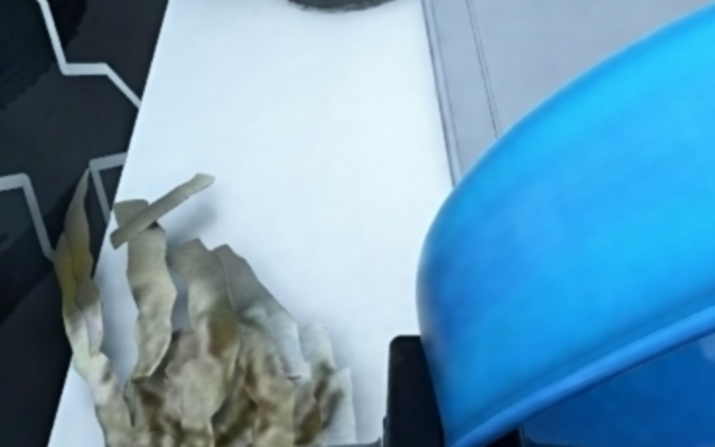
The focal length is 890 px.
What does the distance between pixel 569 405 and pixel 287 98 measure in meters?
0.276

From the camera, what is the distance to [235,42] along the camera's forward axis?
458 mm

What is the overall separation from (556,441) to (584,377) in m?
0.085

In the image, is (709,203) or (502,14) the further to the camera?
(502,14)

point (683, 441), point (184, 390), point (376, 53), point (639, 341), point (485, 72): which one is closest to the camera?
point (639, 341)

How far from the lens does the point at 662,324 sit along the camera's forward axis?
7.8 centimetres

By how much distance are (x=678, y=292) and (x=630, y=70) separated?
0.026m

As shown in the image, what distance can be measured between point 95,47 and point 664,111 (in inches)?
15.42

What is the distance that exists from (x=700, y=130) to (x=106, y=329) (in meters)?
0.330

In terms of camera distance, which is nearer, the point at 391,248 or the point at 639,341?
the point at 639,341

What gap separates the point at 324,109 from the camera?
1.310 feet

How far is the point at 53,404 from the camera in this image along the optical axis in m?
0.364

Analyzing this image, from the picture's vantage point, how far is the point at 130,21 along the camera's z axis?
0.470m

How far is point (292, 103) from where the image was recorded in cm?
41.2

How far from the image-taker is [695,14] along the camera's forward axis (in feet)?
0.305

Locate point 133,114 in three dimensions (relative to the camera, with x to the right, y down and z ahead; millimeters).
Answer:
(-112, -55, 455)

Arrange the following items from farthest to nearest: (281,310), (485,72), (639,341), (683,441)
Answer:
(485,72) > (281,310) > (683,441) > (639,341)

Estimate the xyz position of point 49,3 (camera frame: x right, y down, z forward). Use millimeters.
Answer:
(-140, -100, 414)

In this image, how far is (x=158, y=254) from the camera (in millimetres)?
340

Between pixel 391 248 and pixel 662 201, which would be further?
pixel 391 248

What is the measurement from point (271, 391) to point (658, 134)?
0.676 feet

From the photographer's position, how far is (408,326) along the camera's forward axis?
1.030 feet

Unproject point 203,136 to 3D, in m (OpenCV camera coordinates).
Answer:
(-0.073, -0.041, 0.426)
